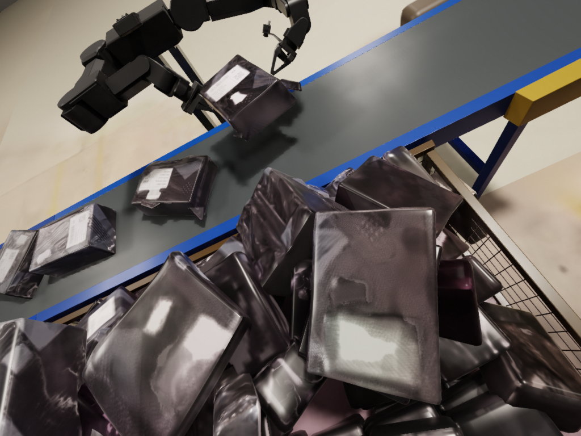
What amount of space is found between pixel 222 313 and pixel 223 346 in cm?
5.7

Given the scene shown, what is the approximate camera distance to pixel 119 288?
1.001m

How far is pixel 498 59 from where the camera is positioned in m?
0.945

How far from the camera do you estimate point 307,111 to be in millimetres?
1139

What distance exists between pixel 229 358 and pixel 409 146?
866 millimetres

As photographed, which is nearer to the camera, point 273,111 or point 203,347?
point 203,347

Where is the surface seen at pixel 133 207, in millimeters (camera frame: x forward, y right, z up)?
(1233, -748, 50)

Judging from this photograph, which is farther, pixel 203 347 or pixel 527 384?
pixel 527 384

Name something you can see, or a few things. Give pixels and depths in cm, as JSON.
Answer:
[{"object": "boxy black grey parcel", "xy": [58, 239], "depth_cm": 111.3}, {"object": "boxy dark parcel", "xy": [390, 278], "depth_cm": 44.2}, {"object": "bulky black grey parcel", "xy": [184, 193], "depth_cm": 100.8}]

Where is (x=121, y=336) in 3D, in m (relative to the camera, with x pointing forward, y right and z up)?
(0.498, -0.325, -0.227)

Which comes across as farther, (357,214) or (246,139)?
(246,139)

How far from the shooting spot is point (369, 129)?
3.258ft

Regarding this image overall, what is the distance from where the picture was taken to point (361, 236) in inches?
18.76

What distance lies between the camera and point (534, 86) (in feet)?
2.793

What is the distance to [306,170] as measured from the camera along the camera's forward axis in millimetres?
1006

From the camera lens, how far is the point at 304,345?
54.8cm

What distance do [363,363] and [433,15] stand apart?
1436 millimetres

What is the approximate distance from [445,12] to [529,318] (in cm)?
124.2
